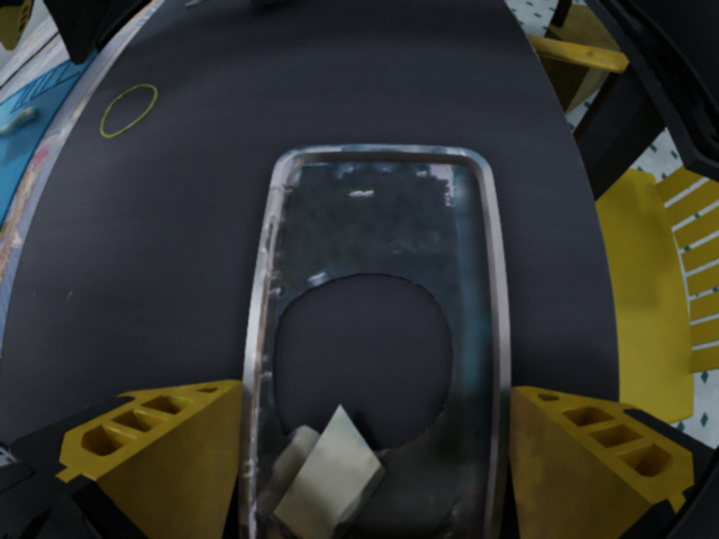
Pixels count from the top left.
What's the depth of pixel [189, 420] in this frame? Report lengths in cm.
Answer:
6.2 cm
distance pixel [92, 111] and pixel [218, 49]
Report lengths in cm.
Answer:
10.1 cm
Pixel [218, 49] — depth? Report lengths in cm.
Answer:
16.1 cm
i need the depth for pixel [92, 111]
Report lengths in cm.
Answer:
15.8 cm
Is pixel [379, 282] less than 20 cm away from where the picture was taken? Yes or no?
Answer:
yes
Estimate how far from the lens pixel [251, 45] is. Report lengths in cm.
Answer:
15.9 cm
